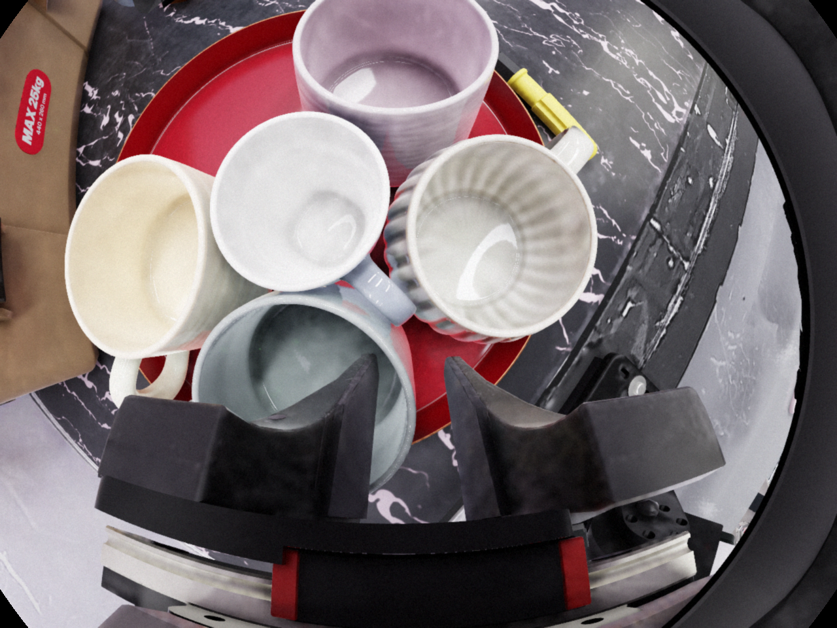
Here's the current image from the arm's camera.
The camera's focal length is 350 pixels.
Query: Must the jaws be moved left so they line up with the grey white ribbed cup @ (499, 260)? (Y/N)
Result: N
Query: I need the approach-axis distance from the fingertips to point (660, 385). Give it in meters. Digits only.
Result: 0.027
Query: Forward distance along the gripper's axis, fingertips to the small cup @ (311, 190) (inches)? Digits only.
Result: 3.7
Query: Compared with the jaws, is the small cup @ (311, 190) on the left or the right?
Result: left
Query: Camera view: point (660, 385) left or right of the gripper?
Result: right
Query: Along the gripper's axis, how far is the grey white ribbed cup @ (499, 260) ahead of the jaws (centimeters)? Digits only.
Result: 7.7
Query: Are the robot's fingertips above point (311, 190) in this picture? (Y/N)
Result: N
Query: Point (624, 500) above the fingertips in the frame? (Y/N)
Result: N
